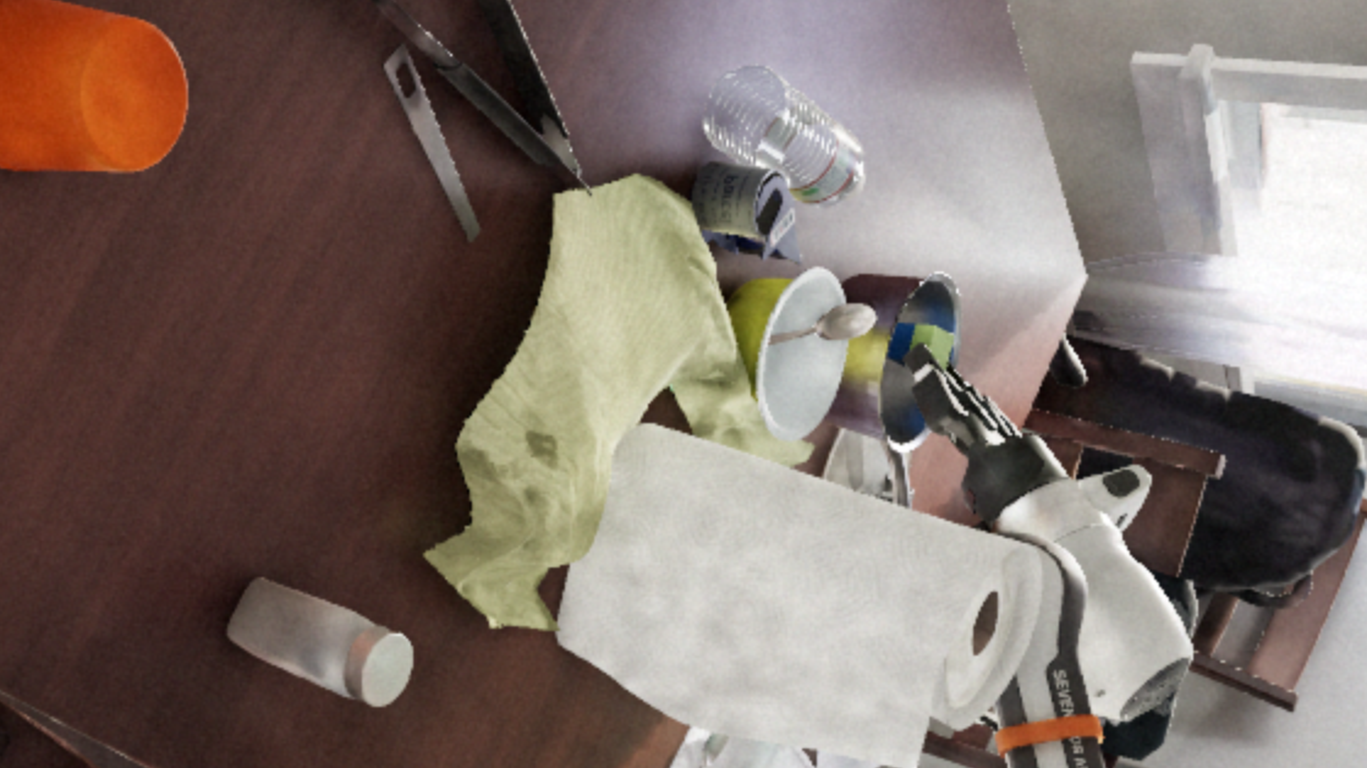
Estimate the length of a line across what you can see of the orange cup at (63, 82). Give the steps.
Actual span ≈ 6.8 cm
Opposite edges: (63, 3), (63, 170)
Span in pixels = 170 - 3 = 167 px
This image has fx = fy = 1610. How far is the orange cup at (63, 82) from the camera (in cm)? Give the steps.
Distance = focal length × actual span / span in pixels = 1610 × 6.8 / 167 = 65.6 cm
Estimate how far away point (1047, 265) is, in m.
1.765
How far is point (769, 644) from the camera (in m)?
1.079
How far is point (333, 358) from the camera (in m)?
0.928
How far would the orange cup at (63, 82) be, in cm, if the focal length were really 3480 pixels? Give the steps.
Distance = focal length × actual span / span in pixels = 3480 × 6.8 / 167 = 141.7 cm
